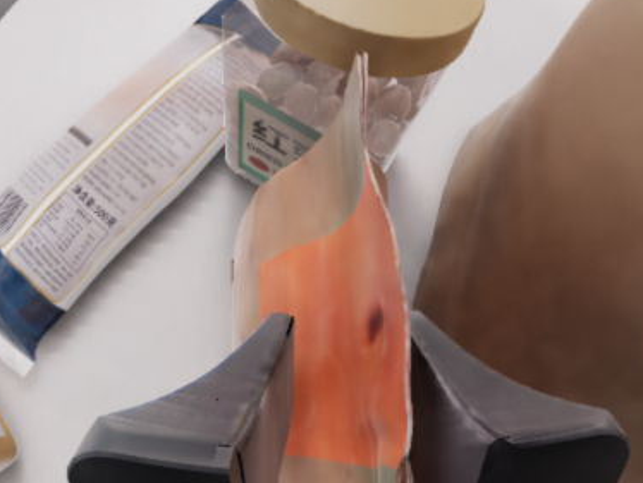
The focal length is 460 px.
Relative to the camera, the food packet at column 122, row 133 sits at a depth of 25.0 cm.
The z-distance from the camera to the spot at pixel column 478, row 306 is 18.1 cm.
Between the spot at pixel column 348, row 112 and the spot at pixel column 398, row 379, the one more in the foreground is the spot at pixel column 398, row 379.
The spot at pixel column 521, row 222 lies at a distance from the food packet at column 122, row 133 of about 22.1 cm.
